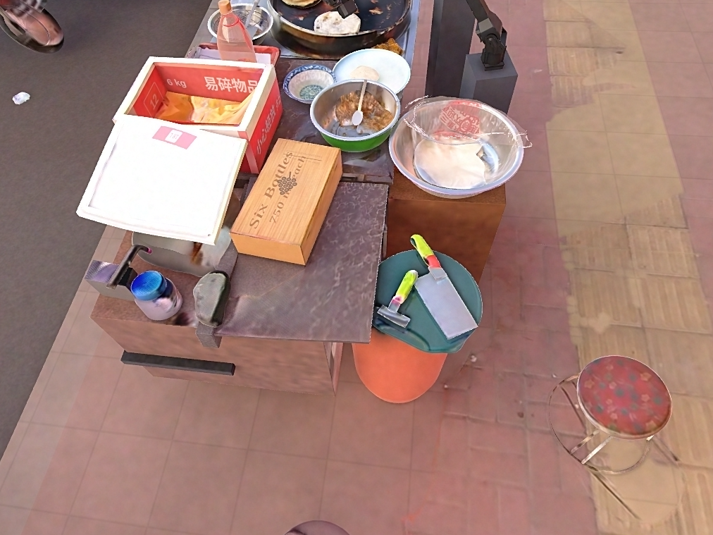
**Camera-wise, the red patterned stool at (638, 408) or the cleaver at (431, 294), which is closer?**
cleaver

**Checking: how far is pixel (590, 443) from my camera right now in metres? Roughly is fine.**
1.7

**Pixel (85, 348) nearer to the lens than the green metal bowl at (349, 140)?**
Nope

**Please verify whether the lens is less than 3 metres from the wooden box at (276, 213).**
Yep

**More than 5 metres between the camera and pixel (702, 290)?**
Nope

**what depth is pixel (459, 42) at
(in metres) Roughly is fine.**
2.2

